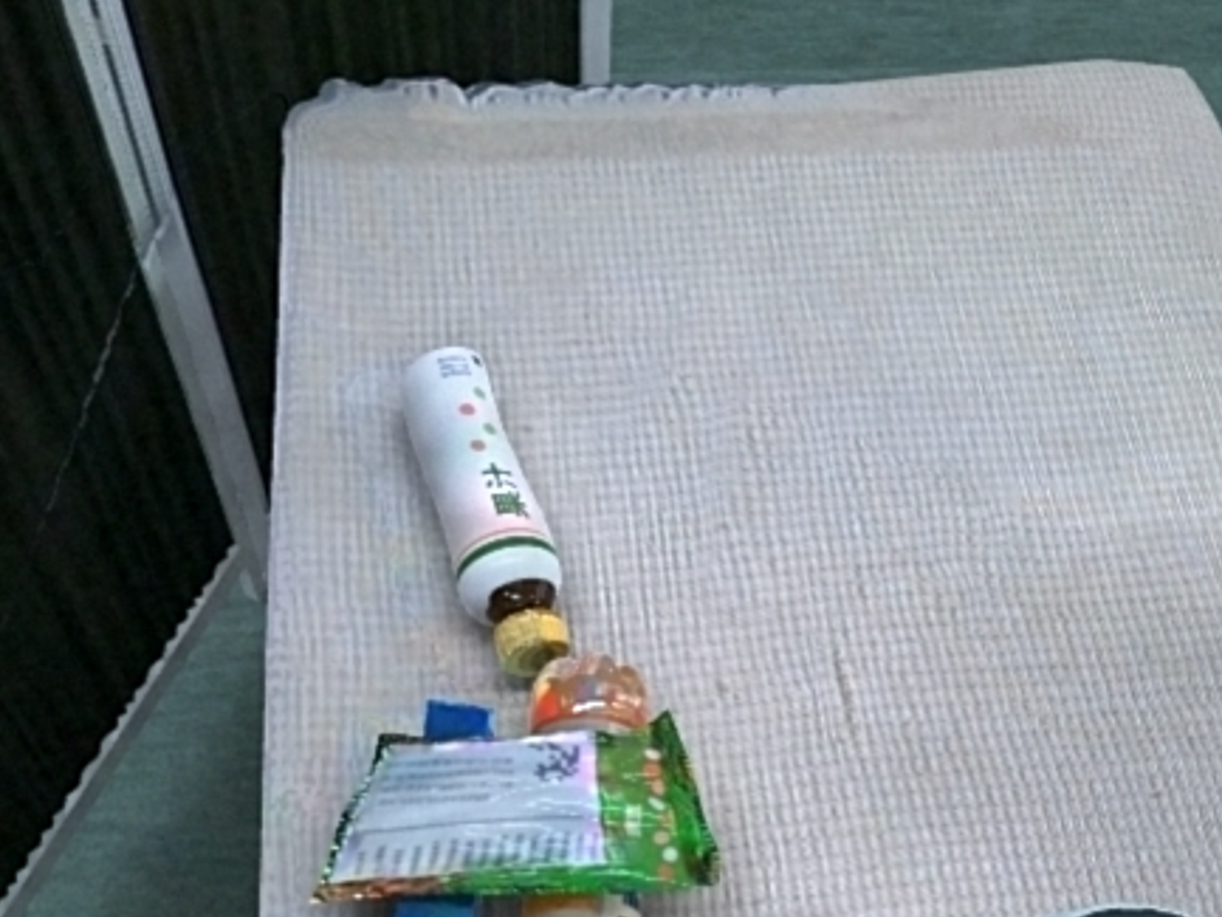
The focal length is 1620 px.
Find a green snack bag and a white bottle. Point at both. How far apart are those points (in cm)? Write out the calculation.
Green snack bag: pixel (605, 780), depth ≈ 83.3 cm
White bottle: pixel (506, 585), depth ≈ 92.5 cm
Gap in the image plane ≈ 12.2 cm
Depth gap = 92.5 − 83.3 = 9.2 cm
Total distance = √(gap in the image plane² + depth gap²) = √(12.2² + 9.2²) = 15.3 cm
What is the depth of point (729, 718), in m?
0.95
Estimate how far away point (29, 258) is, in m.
1.17
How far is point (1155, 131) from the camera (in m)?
1.23
